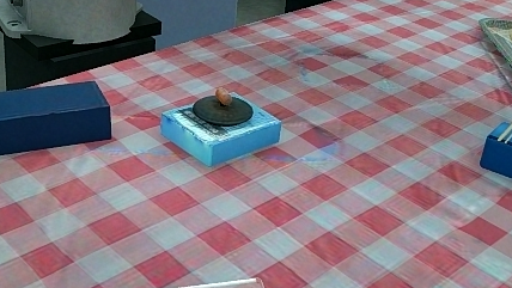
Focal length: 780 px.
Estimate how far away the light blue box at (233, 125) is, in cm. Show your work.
Physical span ~ 10.0 cm
Edges: (173, 143), (271, 115)
Apparent span = sqrt((271 - 173)**2 + (143 - 115)**2) = 102 px
Depth = focal length * physical span / apparent span = 780 * 10.0 / 102 = 76.5 cm
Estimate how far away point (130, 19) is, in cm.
96.7
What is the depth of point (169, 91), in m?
0.845
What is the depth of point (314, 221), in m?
0.650
